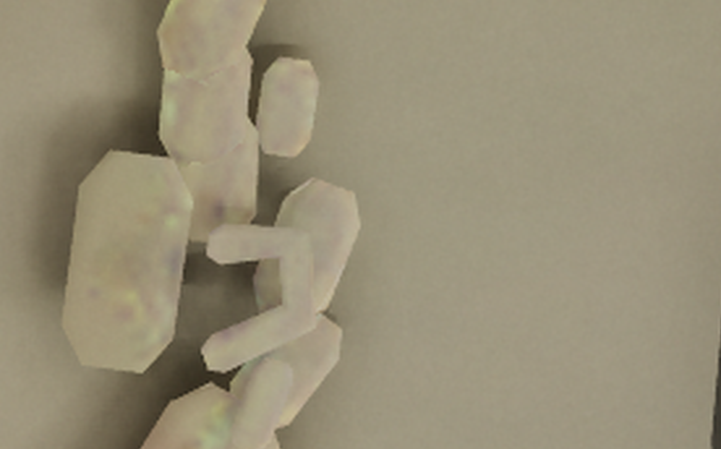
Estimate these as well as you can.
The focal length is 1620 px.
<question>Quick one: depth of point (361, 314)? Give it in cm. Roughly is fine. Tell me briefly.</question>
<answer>Roughly 13 cm from the viewpoint.</answer>
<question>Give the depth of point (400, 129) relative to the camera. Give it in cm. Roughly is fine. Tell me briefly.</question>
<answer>Estimated at 13 cm.</answer>
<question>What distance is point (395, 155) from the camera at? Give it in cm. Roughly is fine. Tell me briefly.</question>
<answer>Around 13 cm.</answer>
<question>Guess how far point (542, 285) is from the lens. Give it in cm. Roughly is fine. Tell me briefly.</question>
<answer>The camera is 13 cm from point (542, 285).</answer>
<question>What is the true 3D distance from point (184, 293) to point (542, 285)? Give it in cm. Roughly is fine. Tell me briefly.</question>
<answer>3 cm</answer>
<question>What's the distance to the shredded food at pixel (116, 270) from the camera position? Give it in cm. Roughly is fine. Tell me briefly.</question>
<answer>That's 12 cm.</answer>
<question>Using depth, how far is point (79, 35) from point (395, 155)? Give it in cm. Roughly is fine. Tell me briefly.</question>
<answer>Looks like 3 cm.</answer>
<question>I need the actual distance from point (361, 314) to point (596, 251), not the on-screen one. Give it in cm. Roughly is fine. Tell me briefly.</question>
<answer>Around 2 cm.</answer>
